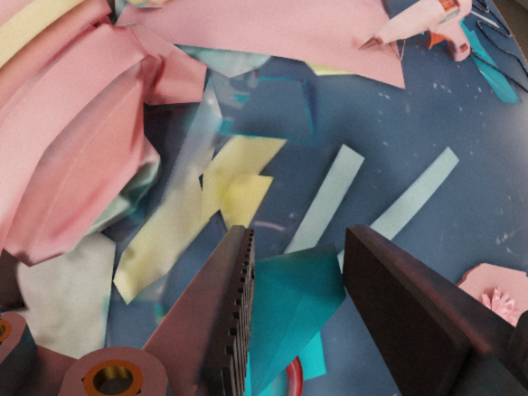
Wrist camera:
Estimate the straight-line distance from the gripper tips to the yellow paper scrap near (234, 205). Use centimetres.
9.2 centimetres
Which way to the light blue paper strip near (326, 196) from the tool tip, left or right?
Right
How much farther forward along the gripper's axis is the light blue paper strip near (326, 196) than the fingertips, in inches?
3.6 inches
